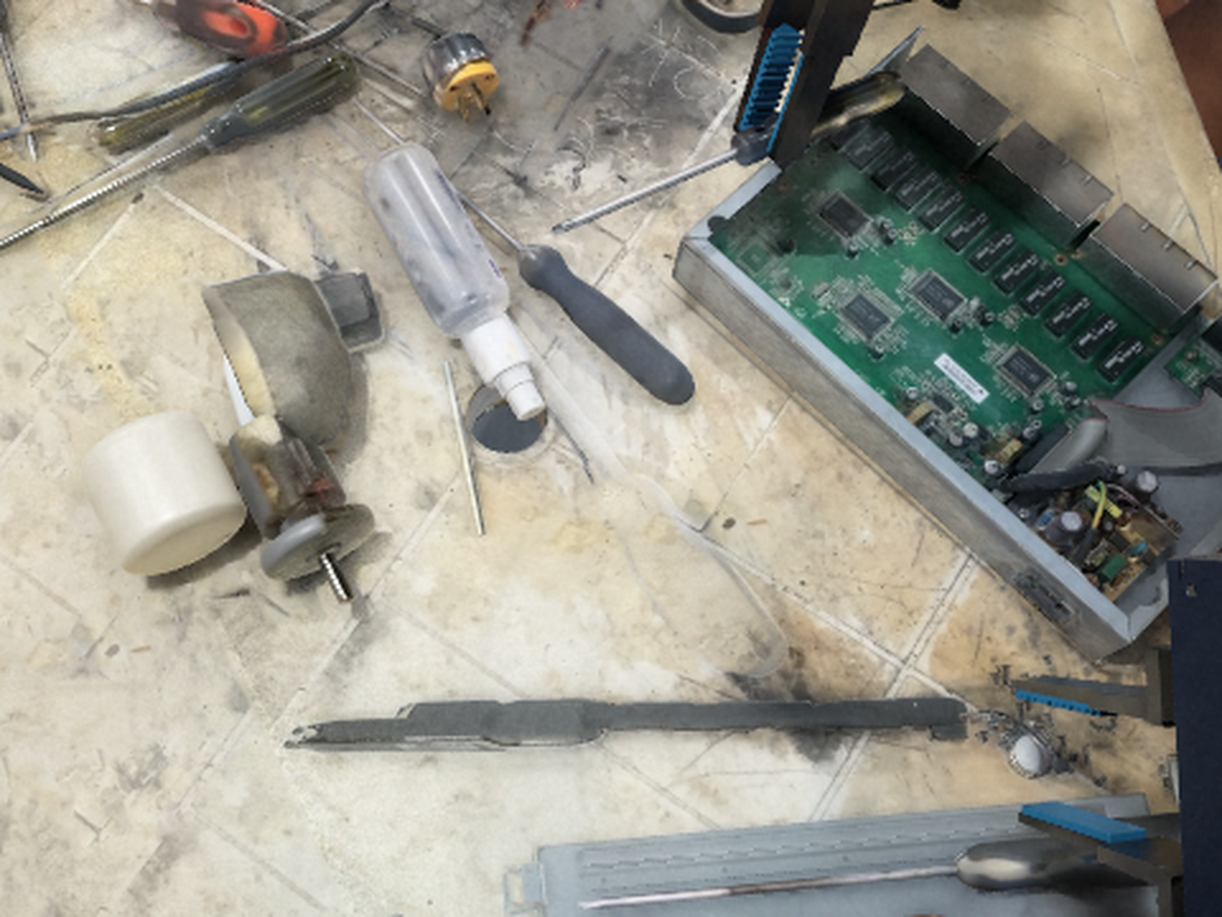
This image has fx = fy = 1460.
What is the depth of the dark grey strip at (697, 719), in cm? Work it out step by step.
Actual size: about 30.9 cm
Edges: (313, 725), (969, 716)
Apparent size = sqrt((969 - 313)^2 + (725 - 716)^2) = 656 px
Depth = focal length * actual size / apparent size = 1460 * 30.9 / 656 = 68.8 cm
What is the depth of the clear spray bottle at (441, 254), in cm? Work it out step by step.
Actual size: about 10.1 cm
Edges: (383, 153), (478, 318)
Apparent size = sqrt((478 - 383)^2 + (318 - 153)^2) = 190 px
Depth = focal length * actual size / apparent size = 1460 * 10.1 / 190 = 77.6 cm
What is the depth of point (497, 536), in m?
0.731
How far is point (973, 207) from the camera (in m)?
0.769
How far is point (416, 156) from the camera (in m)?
0.754
